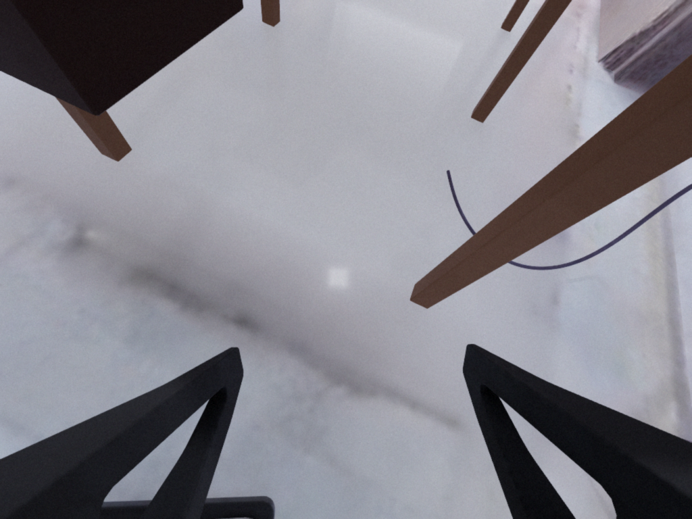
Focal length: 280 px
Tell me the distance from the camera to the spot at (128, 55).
Approx. 28.5 centimeters.
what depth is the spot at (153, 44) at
Approx. 30.5 centimeters.
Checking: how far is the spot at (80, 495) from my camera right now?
Approx. 4.9 centimeters.
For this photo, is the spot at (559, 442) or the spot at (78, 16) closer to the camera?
The spot at (559, 442).
